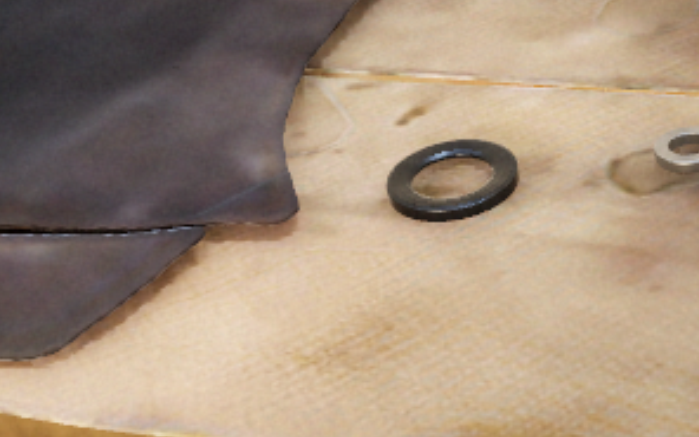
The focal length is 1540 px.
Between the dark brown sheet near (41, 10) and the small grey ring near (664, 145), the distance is twenty-one centimetres.
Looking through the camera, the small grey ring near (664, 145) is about thirty-four centimetres away.
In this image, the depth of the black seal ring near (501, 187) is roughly thirty-four centimetres.
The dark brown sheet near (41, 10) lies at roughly forty-seven centimetres from the camera.
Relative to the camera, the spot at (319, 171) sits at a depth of thirty-seven centimetres.
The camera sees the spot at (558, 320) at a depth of thirty centimetres.
